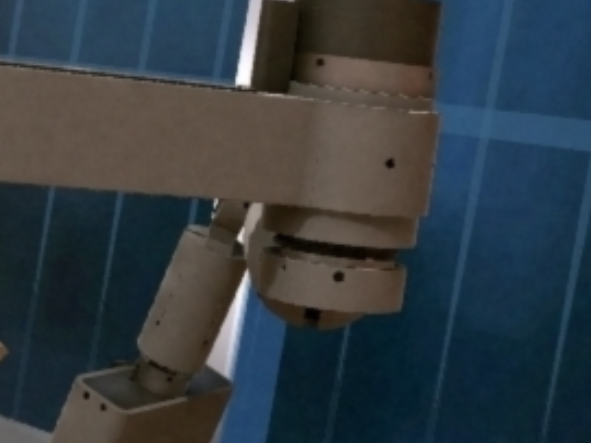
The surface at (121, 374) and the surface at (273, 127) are 41 centimeters apart.
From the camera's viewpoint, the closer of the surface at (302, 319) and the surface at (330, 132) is the surface at (330, 132).
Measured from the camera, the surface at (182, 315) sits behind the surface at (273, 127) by 35 centimeters.
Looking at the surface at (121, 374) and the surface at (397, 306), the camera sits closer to the surface at (397, 306).
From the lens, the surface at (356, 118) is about 70 centimeters away.
